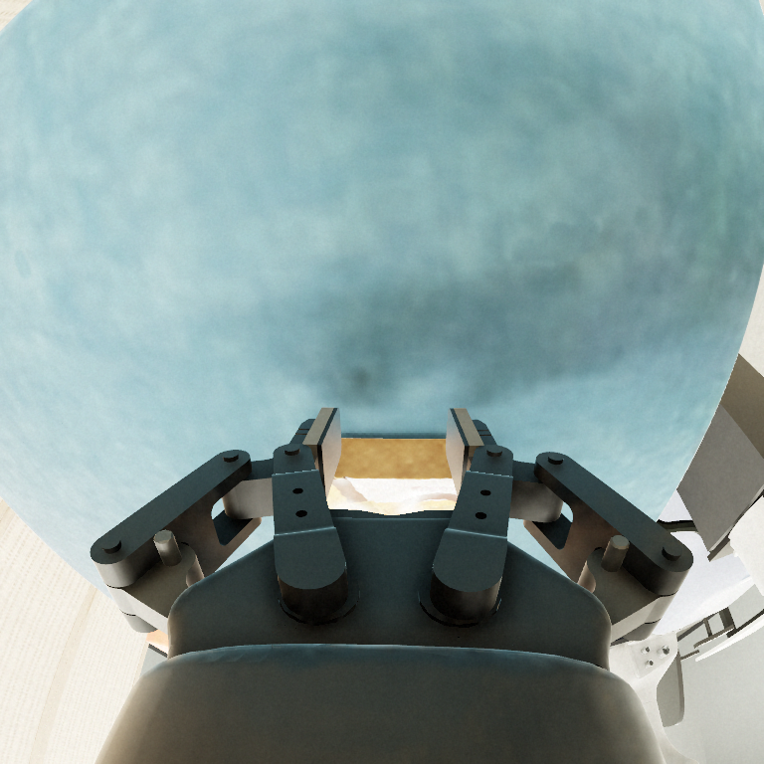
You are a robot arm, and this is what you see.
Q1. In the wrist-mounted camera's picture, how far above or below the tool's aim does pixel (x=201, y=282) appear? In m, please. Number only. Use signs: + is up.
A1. 0.063

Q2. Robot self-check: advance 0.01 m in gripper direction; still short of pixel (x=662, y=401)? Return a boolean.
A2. true

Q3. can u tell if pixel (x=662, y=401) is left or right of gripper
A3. right

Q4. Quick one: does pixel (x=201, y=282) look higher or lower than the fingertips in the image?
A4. higher

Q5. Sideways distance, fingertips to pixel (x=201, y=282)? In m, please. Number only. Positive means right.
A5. -0.081

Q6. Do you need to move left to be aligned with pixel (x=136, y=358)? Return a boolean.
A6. true

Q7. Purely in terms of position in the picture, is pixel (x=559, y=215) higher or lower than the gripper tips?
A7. higher

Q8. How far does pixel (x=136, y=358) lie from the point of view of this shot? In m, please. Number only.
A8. 0.167

